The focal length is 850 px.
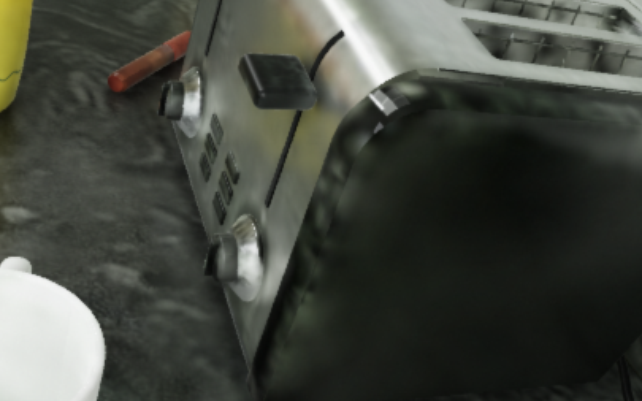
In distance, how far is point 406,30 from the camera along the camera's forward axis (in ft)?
1.151

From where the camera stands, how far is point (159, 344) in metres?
0.429

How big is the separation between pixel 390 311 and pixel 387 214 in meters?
0.060

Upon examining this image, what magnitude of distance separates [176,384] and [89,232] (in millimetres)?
115

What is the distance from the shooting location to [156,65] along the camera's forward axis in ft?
2.051

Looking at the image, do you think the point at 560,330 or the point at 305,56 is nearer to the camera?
the point at 305,56

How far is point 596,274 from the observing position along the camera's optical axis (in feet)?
1.363

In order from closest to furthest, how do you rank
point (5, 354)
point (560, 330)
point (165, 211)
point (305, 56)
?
point (5, 354) < point (305, 56) < point (560, 330) < point (165, 211)

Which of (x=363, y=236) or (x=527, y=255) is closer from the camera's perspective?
(x=363, y=236)

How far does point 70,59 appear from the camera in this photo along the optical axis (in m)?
0.619

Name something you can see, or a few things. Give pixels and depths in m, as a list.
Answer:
- silver toaster (419, 75): 0.331 m
- red marker (165, 54): 0.636 m
- white mug (24, 368): 0.342 m

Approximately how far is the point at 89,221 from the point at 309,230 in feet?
0.609

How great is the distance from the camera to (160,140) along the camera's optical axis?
1.871ft

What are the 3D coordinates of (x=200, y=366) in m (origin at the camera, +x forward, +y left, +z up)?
(0.425, 0.059, -0.082)

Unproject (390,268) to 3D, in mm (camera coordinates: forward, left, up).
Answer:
(364, -30, -29)

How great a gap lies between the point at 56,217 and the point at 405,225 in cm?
22.5

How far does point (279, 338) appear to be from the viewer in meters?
0.380

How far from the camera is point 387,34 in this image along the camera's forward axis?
34.7 centimetres
